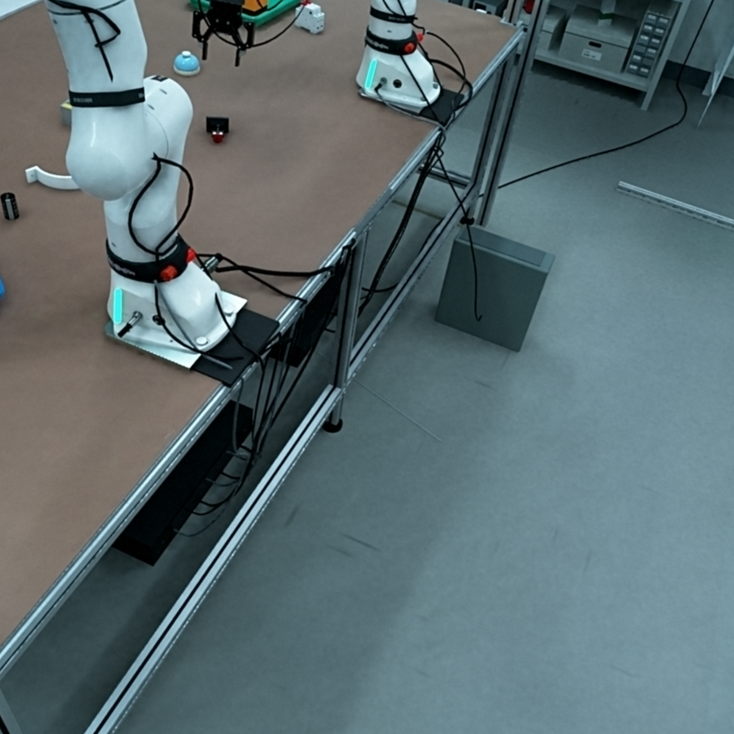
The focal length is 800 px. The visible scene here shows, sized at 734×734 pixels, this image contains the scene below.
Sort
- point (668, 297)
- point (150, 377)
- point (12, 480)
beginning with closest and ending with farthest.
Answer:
1. point (12, 480)
2. point (150, 377)
3. point (668, 297)

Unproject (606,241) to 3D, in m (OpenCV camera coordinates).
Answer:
(0.931, -0.489, 3.100)

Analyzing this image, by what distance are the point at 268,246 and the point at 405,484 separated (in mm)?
857

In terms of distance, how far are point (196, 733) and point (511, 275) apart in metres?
1.500

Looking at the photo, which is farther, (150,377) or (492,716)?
(492,716)

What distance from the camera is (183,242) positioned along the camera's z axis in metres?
1.329

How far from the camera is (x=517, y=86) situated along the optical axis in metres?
2.667

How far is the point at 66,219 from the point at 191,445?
584 mm

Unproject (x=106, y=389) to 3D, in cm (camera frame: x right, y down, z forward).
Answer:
(-41.9, 3.6, 128.5)

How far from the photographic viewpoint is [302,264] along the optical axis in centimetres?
156.8

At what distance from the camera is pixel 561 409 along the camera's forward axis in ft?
7.998

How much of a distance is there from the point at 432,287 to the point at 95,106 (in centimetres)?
180.7

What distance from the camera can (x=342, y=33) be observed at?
2.340m

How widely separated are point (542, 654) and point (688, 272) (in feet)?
5.712

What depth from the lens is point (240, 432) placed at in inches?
84.40

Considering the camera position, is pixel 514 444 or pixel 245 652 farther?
pixel 514 444

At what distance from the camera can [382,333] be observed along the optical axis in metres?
2.352

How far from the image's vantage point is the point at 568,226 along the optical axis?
313.9cm

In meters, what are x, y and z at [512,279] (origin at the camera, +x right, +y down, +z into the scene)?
(0.440, -0.265, 2.414)

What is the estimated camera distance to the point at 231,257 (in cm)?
155.4

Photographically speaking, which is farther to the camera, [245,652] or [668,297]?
[668,297]

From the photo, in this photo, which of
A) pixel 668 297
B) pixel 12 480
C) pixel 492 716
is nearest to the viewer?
pixel 12 480

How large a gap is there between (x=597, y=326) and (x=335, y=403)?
3.573 ft
